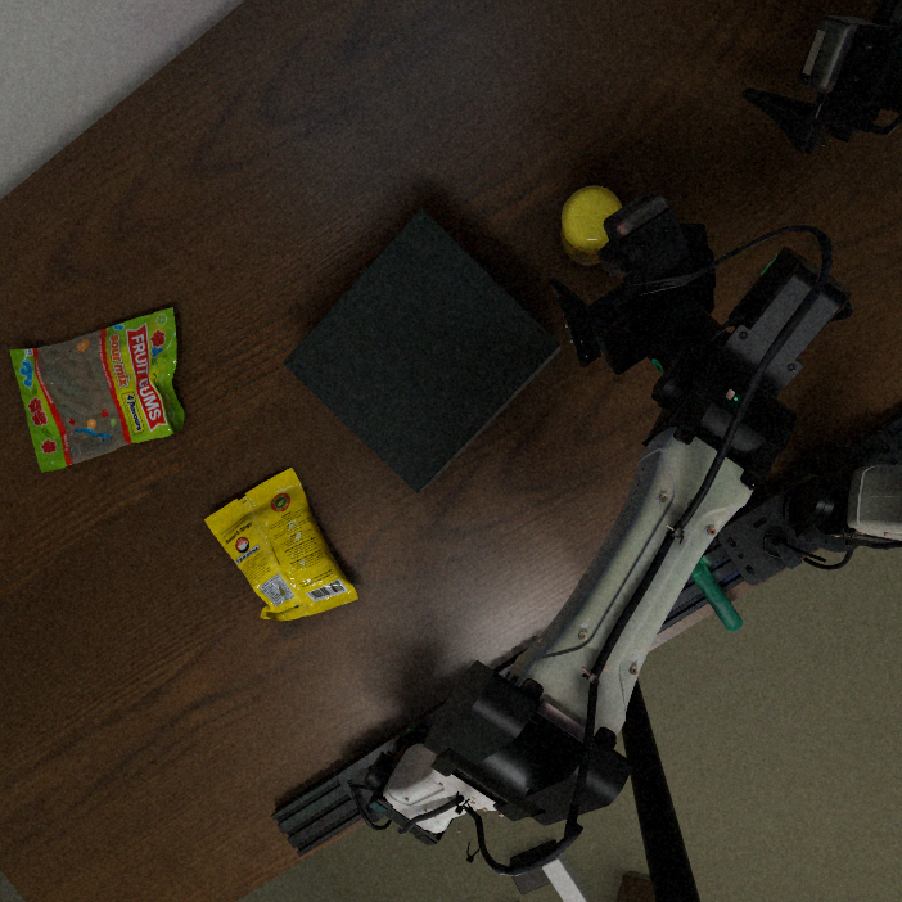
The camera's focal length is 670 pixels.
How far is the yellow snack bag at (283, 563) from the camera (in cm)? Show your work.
Actual span ~ 15.4 cm
Opposite edges: (247, 492), (310, 615)
Span in the image = sqrt((310 - 247)**2 + (615 - 492)**2) = 138 px
Distance from the camera = focal length * actual span / span in the image = 670 * 15.4 / 138 = 74.8 cm
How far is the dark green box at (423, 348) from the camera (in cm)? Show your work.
Actual span ~ 20.1 cm
Opposite edges: (348, 427), (492, 277)
Span in the image = sqrt((492 - 348)**2 + (427 - 277)**2) = 208 px
Distance from the camera = focal length * actual span / span in the image = 670 * 20.1 / 208 = 64.7 cm
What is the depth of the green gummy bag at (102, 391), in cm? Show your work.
Actual span ~ 17.3 cm
Opposite edges: (25, 412), (174, 372)
Span in the image = sqrt((174 - 25)**2 + (412 - 372)**2) = 154 px
Distance from the camera = focal length * actual span / span in the image = 670 * 17.3 / 154 = 75.3 cm
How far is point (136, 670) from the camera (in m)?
0.794
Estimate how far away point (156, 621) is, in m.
0.785
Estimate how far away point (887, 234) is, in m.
0.687
